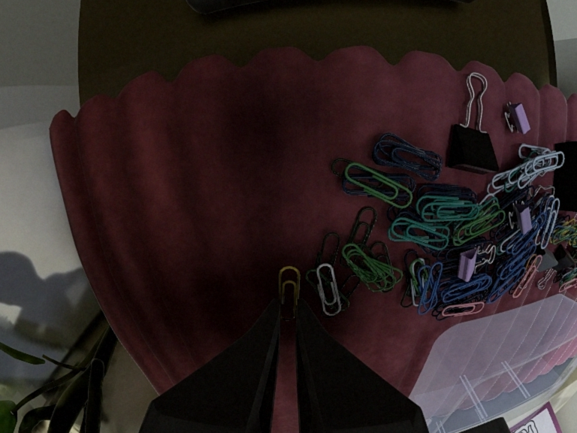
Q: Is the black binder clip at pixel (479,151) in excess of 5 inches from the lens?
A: No
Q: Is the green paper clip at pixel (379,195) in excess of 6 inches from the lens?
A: No
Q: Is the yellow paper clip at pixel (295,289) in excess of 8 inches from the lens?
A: No
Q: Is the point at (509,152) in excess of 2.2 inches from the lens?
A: Yes
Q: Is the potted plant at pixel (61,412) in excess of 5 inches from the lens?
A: Yes
